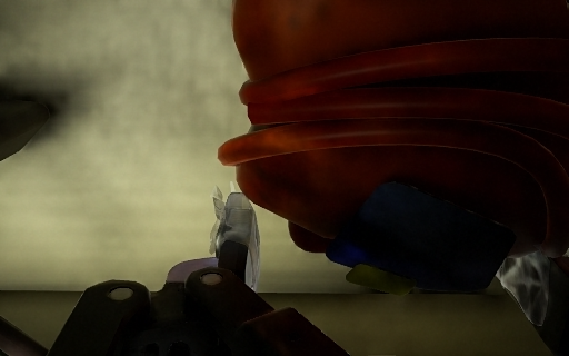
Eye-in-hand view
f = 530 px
[INFO] lateral correction for the spot at [486, 295]: Right
[INFO] shift to point the gripper at the spot at [287, 251]: Left by 28 mm, down by 46 mm
[INFO] left-right and up-down from the gripper's centerline to the spot at [25, 230]: Left by 151 mm, down by 35 mm
[INFO] axial distance tip to the spot at [287, 251]: 56 mm
